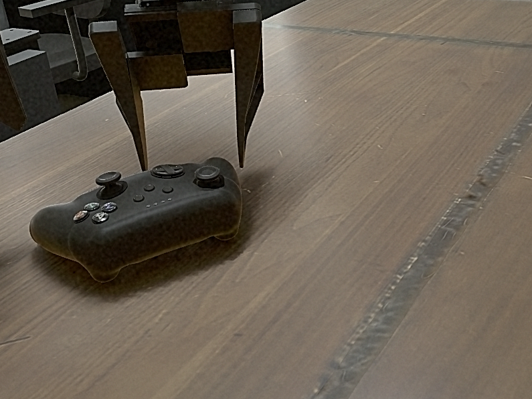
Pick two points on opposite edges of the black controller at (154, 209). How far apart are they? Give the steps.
Physical size ~ 14.0 cm
Opposite edges: (44, 248), (239, 180)
Apparent size = sqrt((239 - 44)**2 + (248 - 180)**2) = 207 px
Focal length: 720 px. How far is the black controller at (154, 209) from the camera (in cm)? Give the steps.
Depth = focal length * physical size / apparent size = 720 * 14.0 / 207 = 48.7 cm
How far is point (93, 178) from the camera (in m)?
0.633
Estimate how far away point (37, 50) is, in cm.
107.2
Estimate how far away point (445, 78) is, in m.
0.782
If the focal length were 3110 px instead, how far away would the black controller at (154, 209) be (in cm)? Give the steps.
Depth = focal length * physical size / apparent size = 3110 * 14.0 / 207 = 210.3 cm
